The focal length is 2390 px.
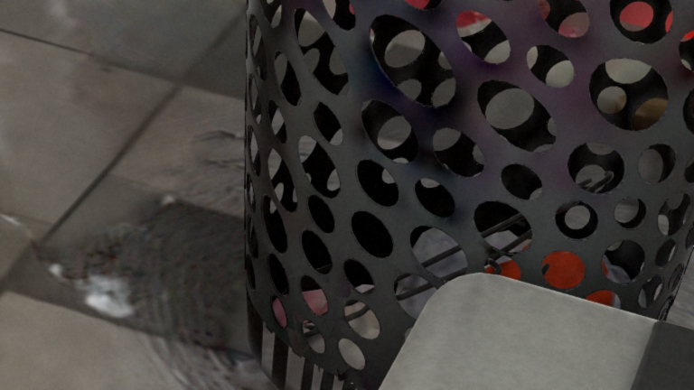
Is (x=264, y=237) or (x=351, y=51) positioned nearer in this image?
(x=351, y=51)

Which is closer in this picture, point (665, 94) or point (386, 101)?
point (386, 101)

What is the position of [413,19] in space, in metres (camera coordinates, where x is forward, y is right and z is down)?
(1.420, 0.039, -0.104)

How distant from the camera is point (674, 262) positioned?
1577mm

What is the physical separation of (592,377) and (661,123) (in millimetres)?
193

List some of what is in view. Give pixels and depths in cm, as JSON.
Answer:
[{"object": "black laundry basket", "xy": [341, 220], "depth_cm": 152.0}, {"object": "grey hanger", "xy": [587, 181], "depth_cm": 173.5}]

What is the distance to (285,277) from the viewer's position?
1773 millimetres

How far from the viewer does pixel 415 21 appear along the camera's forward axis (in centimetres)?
142.0

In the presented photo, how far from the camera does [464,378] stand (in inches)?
52.34

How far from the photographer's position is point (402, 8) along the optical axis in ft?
4.660

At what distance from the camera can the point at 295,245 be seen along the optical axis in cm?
156.1

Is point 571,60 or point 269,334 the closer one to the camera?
point 571,60

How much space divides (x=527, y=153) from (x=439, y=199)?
37.4 cm

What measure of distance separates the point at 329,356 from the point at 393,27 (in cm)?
29.9

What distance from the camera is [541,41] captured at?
1408mm

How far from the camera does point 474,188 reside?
146.9cm

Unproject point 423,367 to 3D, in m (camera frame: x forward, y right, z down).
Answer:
(1.338, 0.043, 0.097)

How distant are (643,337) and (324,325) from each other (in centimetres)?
25.0
